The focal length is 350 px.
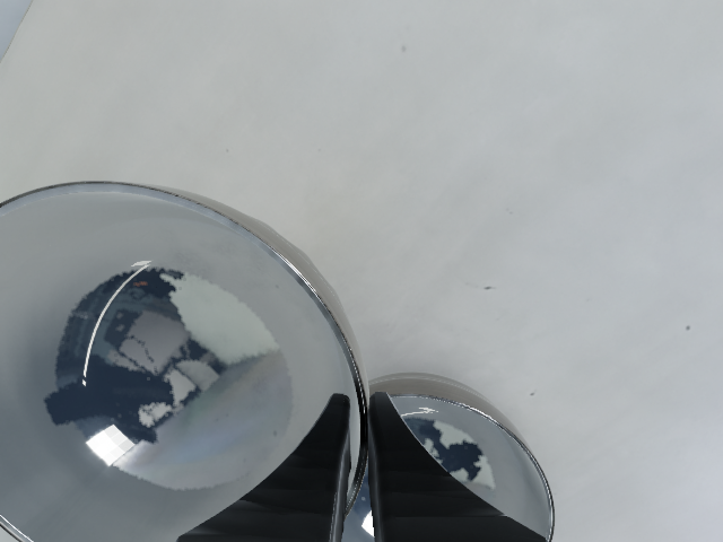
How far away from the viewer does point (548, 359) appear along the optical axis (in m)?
0.233

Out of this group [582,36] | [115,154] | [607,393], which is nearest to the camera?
[582,36]

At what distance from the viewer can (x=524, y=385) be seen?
23.9 centimetres

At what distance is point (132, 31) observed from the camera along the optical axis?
0.236 metres

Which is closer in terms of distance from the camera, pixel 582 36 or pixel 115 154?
pixel 582 36

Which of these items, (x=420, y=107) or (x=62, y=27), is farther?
(x=62, y=27)

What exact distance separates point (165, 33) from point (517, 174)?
9.80 inches

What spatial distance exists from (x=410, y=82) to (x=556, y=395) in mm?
226

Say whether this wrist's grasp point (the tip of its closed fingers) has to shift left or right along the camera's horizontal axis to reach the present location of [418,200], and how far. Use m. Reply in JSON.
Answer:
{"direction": "right", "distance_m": 0.038}

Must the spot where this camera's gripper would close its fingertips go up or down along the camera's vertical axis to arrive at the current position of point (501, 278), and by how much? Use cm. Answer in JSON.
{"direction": "up", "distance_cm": 4.4}

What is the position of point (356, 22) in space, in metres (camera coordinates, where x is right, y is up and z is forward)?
(-0.003, 0.152, 0.212)

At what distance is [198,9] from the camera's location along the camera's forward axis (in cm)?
22.6

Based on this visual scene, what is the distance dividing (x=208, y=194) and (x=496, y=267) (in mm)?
206

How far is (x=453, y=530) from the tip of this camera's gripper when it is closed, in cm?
6.8

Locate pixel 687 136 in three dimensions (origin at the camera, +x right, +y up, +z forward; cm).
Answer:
(18.3, 7.6, 19.5)

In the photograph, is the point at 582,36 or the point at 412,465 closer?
the point at 412,465

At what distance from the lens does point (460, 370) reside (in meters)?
0.244

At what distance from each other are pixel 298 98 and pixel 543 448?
0.960 ft

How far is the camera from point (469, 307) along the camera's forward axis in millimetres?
235

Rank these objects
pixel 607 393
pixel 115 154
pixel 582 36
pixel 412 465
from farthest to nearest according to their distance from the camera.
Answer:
pixel 115 154
pixel 607 393
pixel 582 36
pixel 412 465

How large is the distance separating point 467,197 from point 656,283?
12.6 centimetres

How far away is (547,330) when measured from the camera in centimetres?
22.9

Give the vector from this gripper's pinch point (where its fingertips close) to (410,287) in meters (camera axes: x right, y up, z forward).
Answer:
(0.034, 0.038, 0.124)

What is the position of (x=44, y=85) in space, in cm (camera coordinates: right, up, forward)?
(-23.2, 13.6, 25.5)

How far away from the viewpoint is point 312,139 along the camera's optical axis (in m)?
0.230

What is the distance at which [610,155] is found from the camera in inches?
8.00

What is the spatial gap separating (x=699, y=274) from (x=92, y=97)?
1.373 ft
